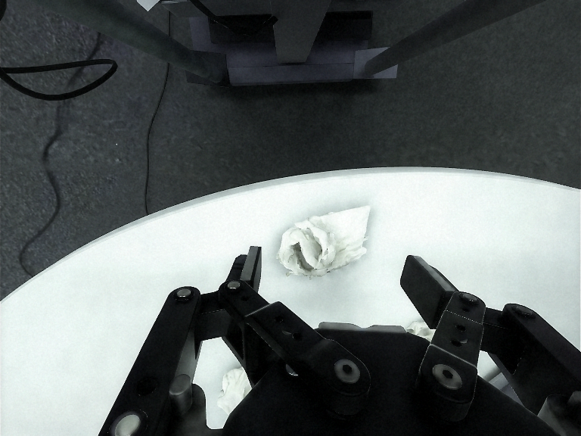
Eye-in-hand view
What is the distance between the surface at (423, 416) and the surface at (354, 119), measured point to point?
1. 0.896 m 2. 1.290 m
1
What is the depth value of the surface at (574, 248)?
1. 0.100 m 2. 0.221 m 3. 0.149 m 4. 0.068 m
2
How far is the surface at (354, 119) from me, looking through this camera?
1. 1.713 m 2. 0.857 m 3. 3.422 m
2
please estimate depth for the surface at (393, 202)
1. 0.144 m 2. 0.201 m
2
Please compute the straight-line distance between the surface at (516, 190) and the surface at (574, 248).
1. 0.085 m 2. 0.161 m
1
Between the surface at (516, 190) and the surface at (126, 87), what's closest to the camera?
1. the surface at (126, 87) 2. the surface at (516, 190)
2
Estimate how far the surface at (393, 202) lies from the surface at (126, 87) in the physical scene.
1. 0.592 m 2. 0.940 m
2
Please determine whether the surface at (81, 299) is closer to the camera than the surface at (423, 416).
1. Yes 2. No
2
